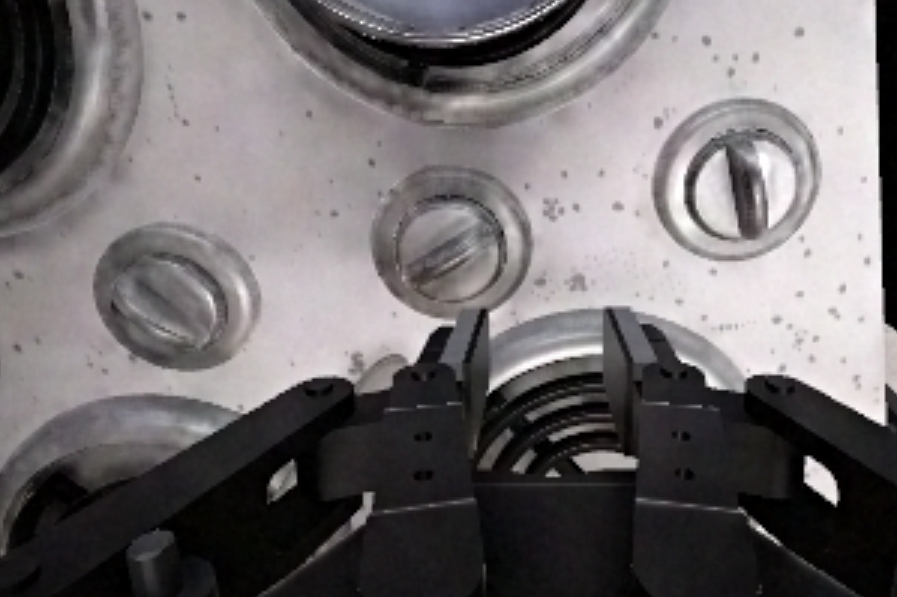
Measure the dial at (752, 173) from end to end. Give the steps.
Actual size ~ 3.5 cm
Opposite edges: (699, 227), (782, 144)
Apparent size = sqrt((782 - 699)**2 + (227 - 144)**2) = 117 px
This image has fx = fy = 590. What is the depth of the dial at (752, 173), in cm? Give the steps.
Depth = focal length * actual size / apparent size = 590 * 3.5 / 117 = 17.6 cm
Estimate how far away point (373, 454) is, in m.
0.11
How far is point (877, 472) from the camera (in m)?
0.08
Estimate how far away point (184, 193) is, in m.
0.19
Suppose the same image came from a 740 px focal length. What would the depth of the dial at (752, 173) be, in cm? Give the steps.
Depth = focal length * actual size / apparent size = 740 * 3.5 / 117 = 22.1 cm
